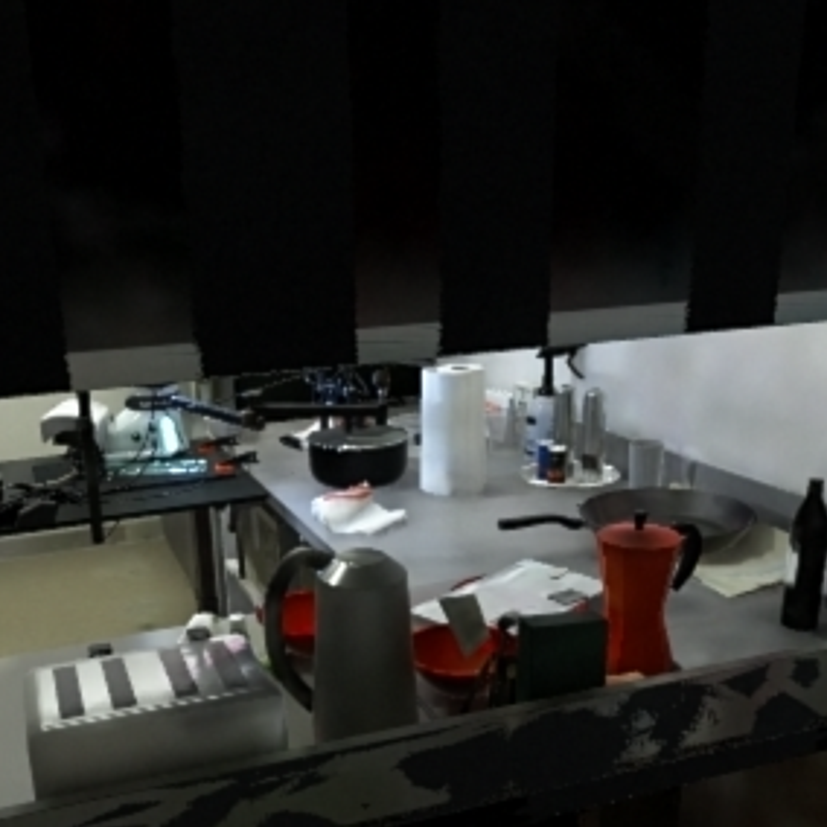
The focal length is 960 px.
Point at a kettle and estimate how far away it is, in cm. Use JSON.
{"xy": [371, 580], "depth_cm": 109.1}
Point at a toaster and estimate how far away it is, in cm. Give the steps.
Position in the image: (205, 700)
Opposite edges: (26, 730), (273, 680)
Size in pixels = √((273 − 26)² + (730 − 680)²) = 252 px
Physical size ≈ 25.1 cm
Distance = focal length × physical size / size in pixels = 960 × 25.1 / 252 = 95.6 cm
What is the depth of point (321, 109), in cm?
80.3
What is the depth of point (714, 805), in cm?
212.4
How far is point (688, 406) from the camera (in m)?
2.029
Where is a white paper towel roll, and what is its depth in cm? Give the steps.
Position in the image: (446, 400)
Opposite edges: (454, 364), (454, 497)
Size in pixels = 497 − 364 = 133 px
Physical size ≈ 29.8 cm
Distance = focal length × physical size / size in pixels = 960 × 29.8 / 133 = 215.1 cm
